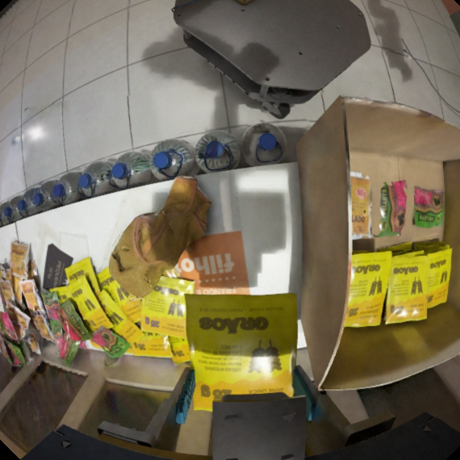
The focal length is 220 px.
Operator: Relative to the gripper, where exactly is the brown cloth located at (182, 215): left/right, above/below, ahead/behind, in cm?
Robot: left by 7.5, up by 14.6 and forward by 13.0
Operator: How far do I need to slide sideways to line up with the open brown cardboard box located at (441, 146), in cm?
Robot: right by 28.3
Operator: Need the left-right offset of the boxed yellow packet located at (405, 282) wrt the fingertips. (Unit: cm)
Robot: right by 25.5
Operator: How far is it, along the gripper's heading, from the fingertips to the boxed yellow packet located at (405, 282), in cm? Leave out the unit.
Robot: 11.0
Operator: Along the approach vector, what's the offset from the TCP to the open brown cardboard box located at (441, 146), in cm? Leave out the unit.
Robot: 2.4
